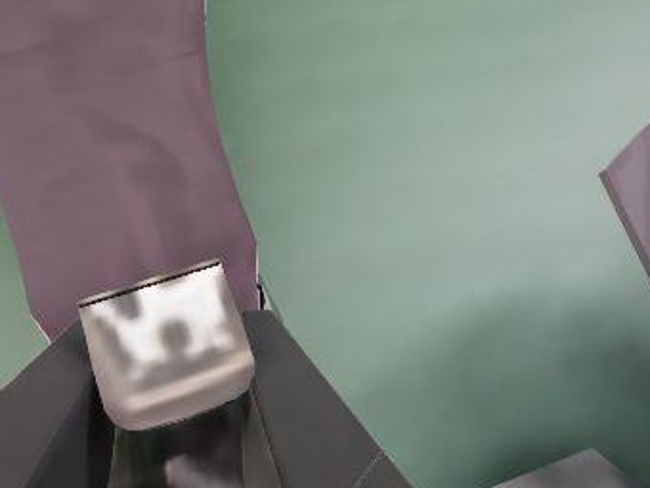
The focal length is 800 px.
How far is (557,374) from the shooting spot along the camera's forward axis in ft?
0.696

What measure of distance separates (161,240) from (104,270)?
0.039 ft

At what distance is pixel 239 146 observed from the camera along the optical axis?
22.4 centimetres

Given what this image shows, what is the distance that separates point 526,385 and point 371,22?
0.117 meters

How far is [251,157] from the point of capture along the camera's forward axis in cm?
22.3

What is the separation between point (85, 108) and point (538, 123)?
14.1 centimetres

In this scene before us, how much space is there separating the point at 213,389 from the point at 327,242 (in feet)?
0.426

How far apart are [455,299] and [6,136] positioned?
12.2 cm

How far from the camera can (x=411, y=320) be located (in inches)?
8.33

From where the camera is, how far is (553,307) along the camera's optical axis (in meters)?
0.219

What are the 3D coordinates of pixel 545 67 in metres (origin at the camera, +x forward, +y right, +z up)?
(0.250, 0.066, 0.054)

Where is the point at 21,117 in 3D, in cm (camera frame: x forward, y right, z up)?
(15.2, -6.0, 2.5)

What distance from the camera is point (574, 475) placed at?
0.191m

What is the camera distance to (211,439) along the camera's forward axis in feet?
0.346

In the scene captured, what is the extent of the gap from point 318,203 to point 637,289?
8.8 cm

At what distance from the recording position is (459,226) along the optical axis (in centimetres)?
22.5

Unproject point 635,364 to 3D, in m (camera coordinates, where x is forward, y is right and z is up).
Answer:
(0.216, 0.078, -0.030)

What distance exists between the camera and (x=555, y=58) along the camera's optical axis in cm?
25.3
